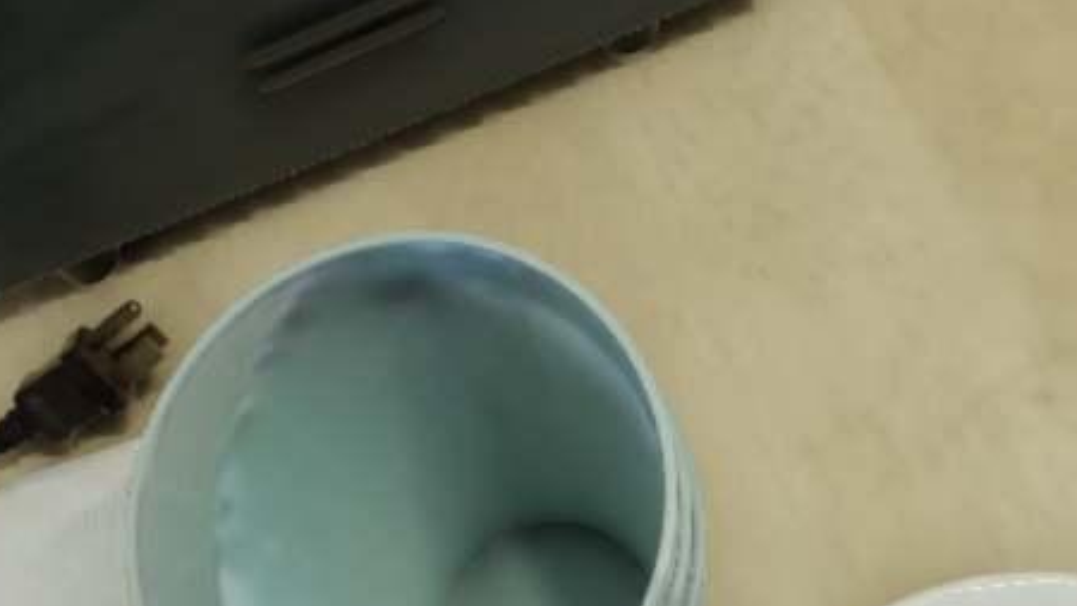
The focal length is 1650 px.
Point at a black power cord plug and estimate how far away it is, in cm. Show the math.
Location: (72, 398)
Edge pixels: (19, 445), (148, 323)
Span in pixels = √((148 − 19)² + (445 − 323)²) = 178 px
Physical span ≈ 4.7 cm
Depth = focal length × physical span ÷ span in pixels = 1650 × 4.7 ÷ 178 = 43.6 cm
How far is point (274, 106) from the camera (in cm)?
41.2
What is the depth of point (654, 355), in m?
0.424
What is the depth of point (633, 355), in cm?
25.5
